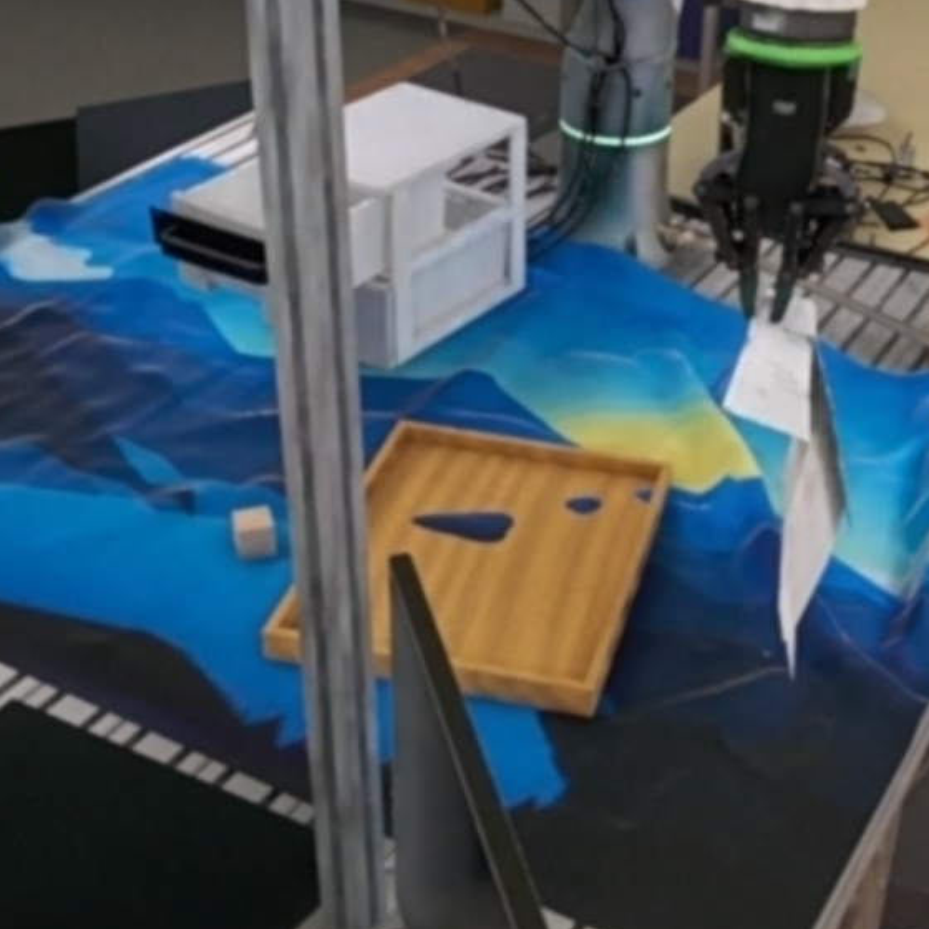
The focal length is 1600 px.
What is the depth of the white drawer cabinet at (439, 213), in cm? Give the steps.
Actual size ≈ 26.9 cm
Endpoints: (433, 91), (446, 335)
Apparent size = √((446 - 433)² + (335 - 91)²) = 244 px
Distance from the camera = focal length × actual size / apparent size = 1600 × 26.9 / 244 = 176.4 cm
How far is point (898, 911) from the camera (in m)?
1.732
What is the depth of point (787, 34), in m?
1.060
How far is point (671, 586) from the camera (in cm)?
134.0
